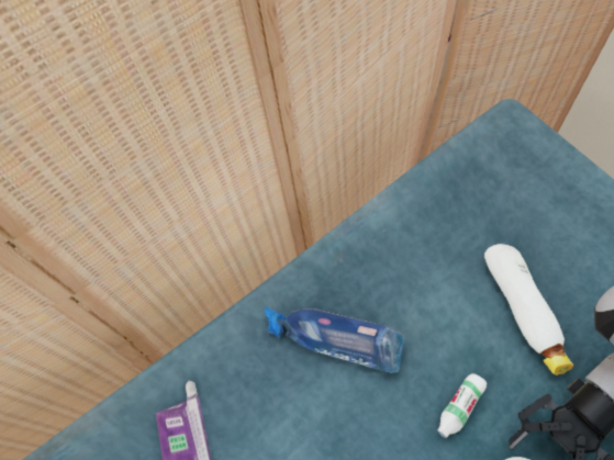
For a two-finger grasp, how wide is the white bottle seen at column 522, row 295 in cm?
About 5.9 cm

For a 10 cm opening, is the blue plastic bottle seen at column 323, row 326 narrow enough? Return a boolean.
True

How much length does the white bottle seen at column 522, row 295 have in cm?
About 22.6 cm

